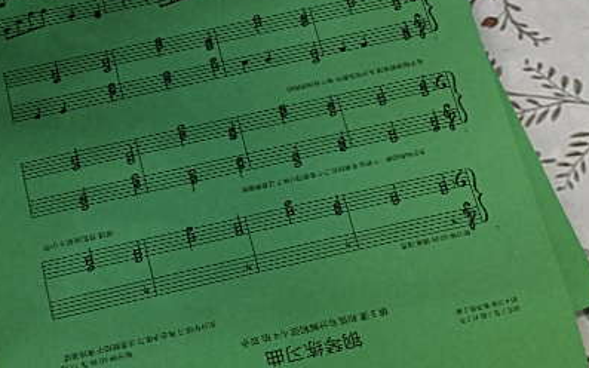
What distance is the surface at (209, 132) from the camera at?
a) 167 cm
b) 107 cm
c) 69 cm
c) 69 cm
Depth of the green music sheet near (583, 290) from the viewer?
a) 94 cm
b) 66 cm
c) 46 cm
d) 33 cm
b) 66 cm
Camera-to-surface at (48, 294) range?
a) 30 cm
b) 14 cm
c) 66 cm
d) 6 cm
c) 66 cm
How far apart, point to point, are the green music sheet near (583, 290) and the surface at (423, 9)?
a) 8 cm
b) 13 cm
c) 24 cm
b) 13 cm
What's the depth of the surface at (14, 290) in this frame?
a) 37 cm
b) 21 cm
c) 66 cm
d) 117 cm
c) 66 cm
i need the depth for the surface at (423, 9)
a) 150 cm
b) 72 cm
b) 72 cm
